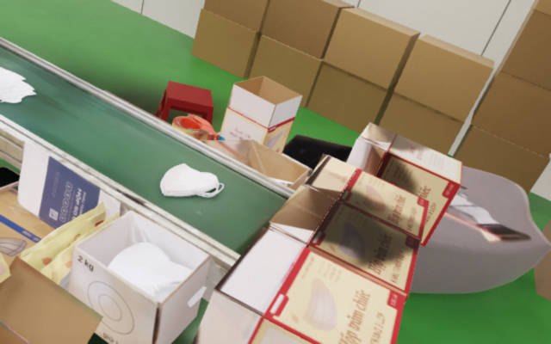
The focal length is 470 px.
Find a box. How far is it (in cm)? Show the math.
Position in the image: (386, 262)
Opposite edges: (285, 203), (413, 271)
Size in the image = sqrt((413 - 285)**2 + (271 - 203)**2) = 145 px
Actual size ~ 28.6 cm
Distance = focal length * actual size / size in the image = 470 * 28.6 / 145 = 92.7 cm
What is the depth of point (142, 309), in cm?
79.9
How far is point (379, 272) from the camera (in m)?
0.860
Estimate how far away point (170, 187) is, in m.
1.039
